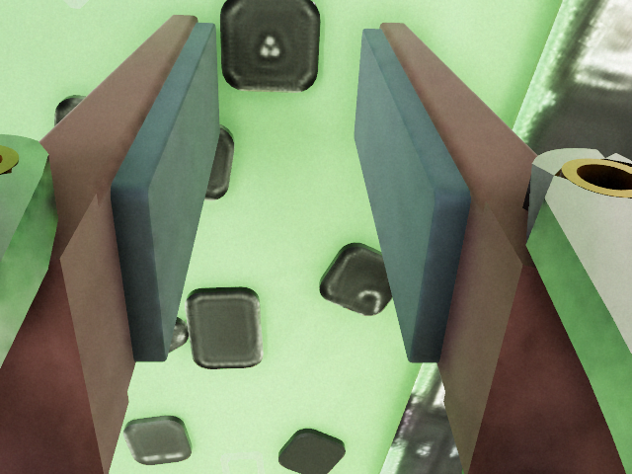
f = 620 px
Operator: In this image, is point x=93, y=271 over 0.11 m away from the camera? True or false?
Robot: False
Operator: For this image, determine the depth of the black keycap located at x=304, y=457. Answer in meters. Number only.
Robot: 0.164
Operator: Distance from point x=554, y=51 to the black keycap located at x=304, y=457, in meters? Number only.
Robot: 0.116
Operator: How far is point x=156, y=170 from where the picture was taken, in meters? Number only.
Robot: 0.054
Operator: From this vantage point, how far off is the small keycap located at x=351, y=280, in meters? Number only.
Robot: 0.135
